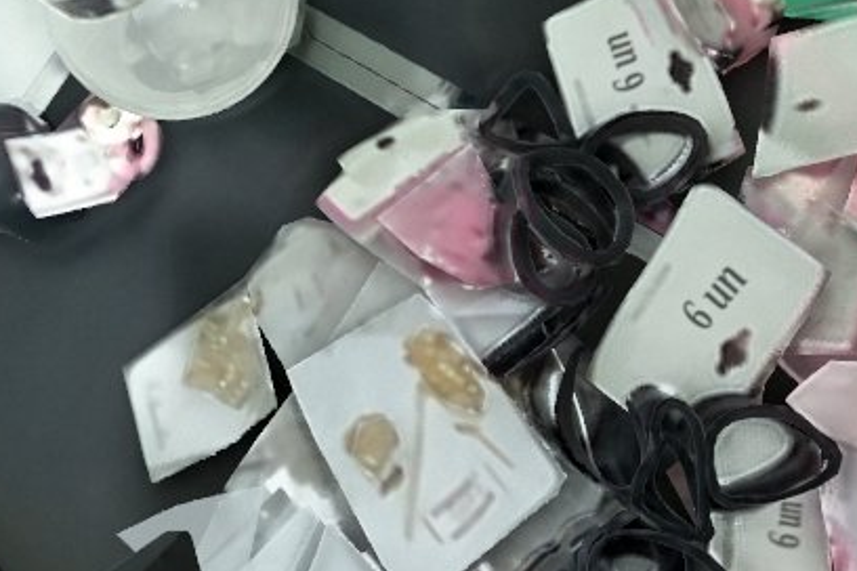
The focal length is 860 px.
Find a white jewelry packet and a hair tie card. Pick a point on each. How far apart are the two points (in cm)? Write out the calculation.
White jewelry packet: at (437, 502), depth ~ 24.4 cm
Hair tie card: at (719, 322), depth ~ 23.3 cm
Difference across the image ~ 9.2 cm
Depth difference = 24.4 - 23.3 = 1.1 cm
Straight-line distance = sqrt(difference across the image**2 + depth difference**2) = sqrt(9.2**2 + 1.1**2) = 9.3 cm
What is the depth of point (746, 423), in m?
0.23
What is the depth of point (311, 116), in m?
0.33
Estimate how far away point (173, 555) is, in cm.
10.6
